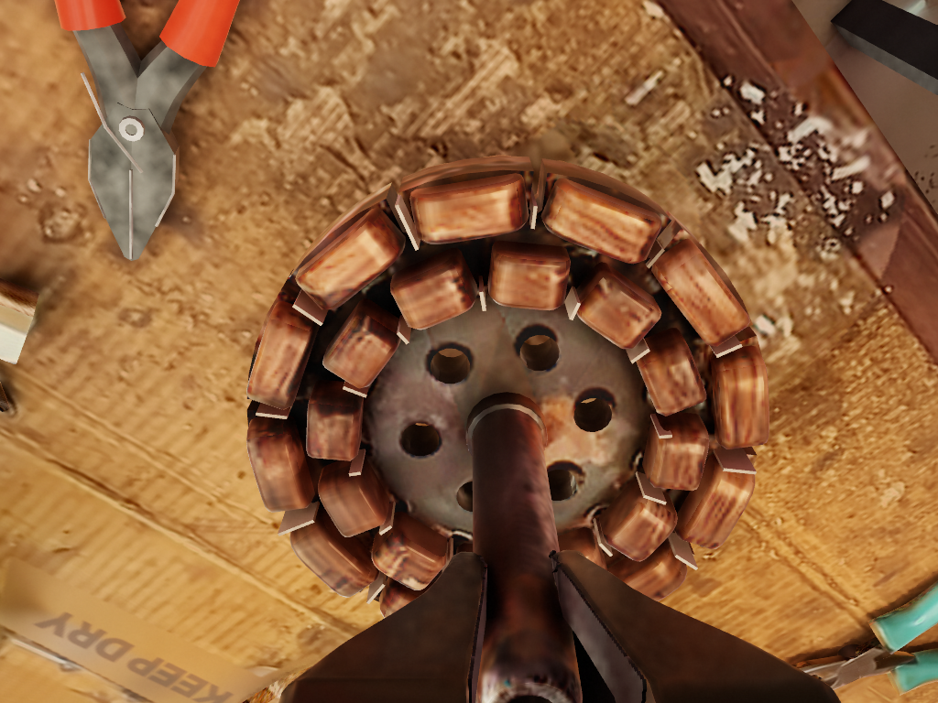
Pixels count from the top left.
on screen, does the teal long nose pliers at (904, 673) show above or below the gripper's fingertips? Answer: below
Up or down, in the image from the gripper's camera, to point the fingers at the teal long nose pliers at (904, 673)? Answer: down
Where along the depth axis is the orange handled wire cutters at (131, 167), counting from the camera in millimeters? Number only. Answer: 239
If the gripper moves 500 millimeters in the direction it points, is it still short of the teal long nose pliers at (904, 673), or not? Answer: no
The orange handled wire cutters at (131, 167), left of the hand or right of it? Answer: left
